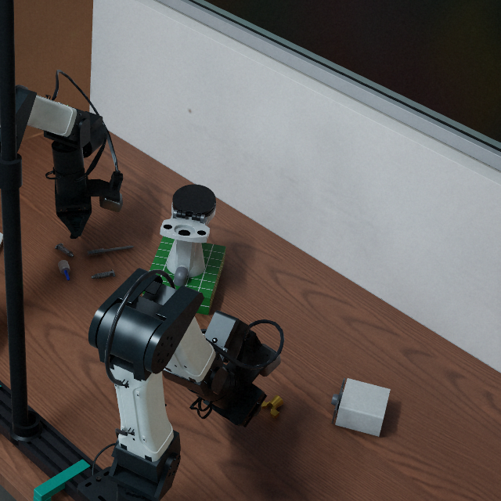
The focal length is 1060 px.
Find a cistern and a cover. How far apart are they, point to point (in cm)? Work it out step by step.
Cistern: pixel (369, 404), depth: about 179.1 cm
Cover: pixel (203, 197), depth: about 202.8 cm
Gap across the image: about 46.5 cm
Depth gap = 202.8 - 179.1 = 23.7 cm
Total distance = sqrt(gap across the image^2 + depth gap^2) = sqrt(46.5^2 + 23.7^2) = 52.2 cm
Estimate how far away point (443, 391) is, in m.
1.913
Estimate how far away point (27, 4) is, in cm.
232.0
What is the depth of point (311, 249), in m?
2.225
